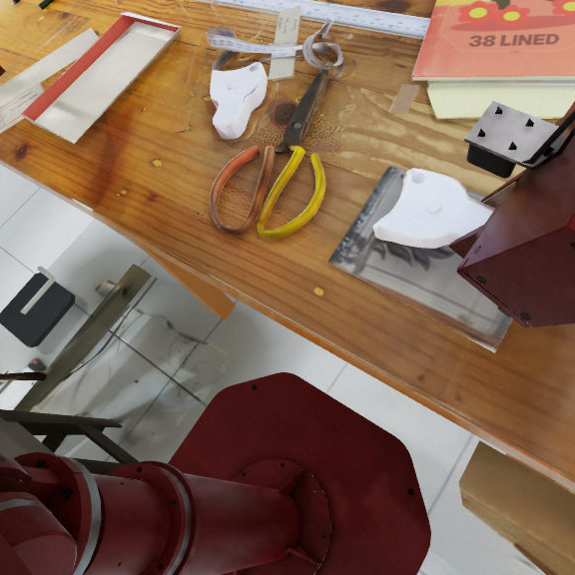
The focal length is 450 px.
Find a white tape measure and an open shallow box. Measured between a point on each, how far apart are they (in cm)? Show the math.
White tape measure: pixel (443, 216), depth ≈ 30.1 cm
Open shallow box: pixel (123, 62), depth ≈ 54.8 cm
Offset in the image plane ≈ 39.1 cm
Depth offset = 54.8 - 30.1 = 24.7 cm
Straight-line distance = sqrt(offset in the image plane^2 + depth offset^2) = sqrt(39.1^2 + 24.7^2) = 46.2 cm
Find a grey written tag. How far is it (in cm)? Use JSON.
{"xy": [291, 22], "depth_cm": 49.8}
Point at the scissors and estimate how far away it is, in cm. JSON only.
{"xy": [296, 130], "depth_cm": 41.4}
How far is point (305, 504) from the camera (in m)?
0.914
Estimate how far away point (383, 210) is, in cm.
35.8
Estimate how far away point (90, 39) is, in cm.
59.1
